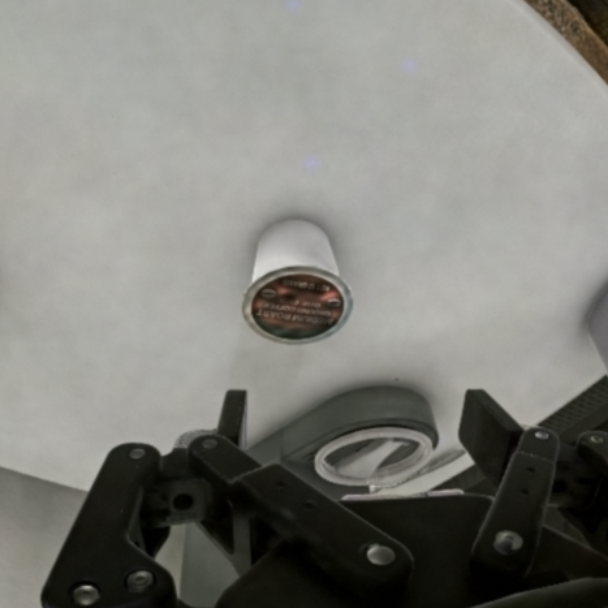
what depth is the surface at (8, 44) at 5.4 inches
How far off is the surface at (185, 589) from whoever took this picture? 13.5 inches
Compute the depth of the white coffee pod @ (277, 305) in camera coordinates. 7.7 inches
